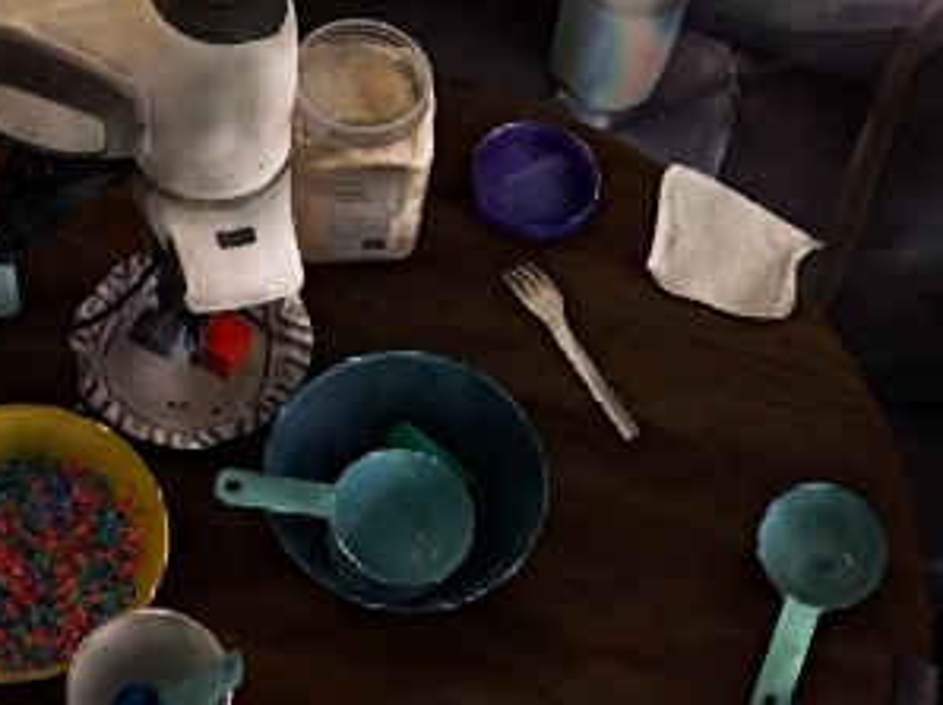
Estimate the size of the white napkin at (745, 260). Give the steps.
Real size: about 10.6 cm
Edge pixels: (658, 219), (794, 283)
Apparent size = sqrt((794 - 658)^2 + (283 - 219)^2) = 150 px
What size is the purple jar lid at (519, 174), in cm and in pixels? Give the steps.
Real size: about 9.3 cm
Edge pixels: (472, 159), (594, 200)
Apparent size = sqrt((594 - 472)^2 + (200 - 159)^2) = 129 px
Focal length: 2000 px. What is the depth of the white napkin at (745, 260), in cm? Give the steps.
Distance from the camera = focal length * real size / apparent size = 2000 * 10.6 / 150 = 141.3 cm
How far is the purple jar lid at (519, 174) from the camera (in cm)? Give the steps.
Distance from the camera = focal length * real size / apparent size = 2000 * 9.3 / 129 = 144.2 cm
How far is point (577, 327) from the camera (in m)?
1.374
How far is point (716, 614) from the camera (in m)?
1.270
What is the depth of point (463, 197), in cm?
142.2
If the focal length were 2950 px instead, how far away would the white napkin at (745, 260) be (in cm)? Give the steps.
Distance from the camera = focal length * real size / apparent size = 2950 * 10.6 / 150 = 208.5 cm
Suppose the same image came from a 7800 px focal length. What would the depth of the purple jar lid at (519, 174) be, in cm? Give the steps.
Distance from the camera = focal length * real size / apparent size = 7800 * 9.3 / 129 = 562.3 cm
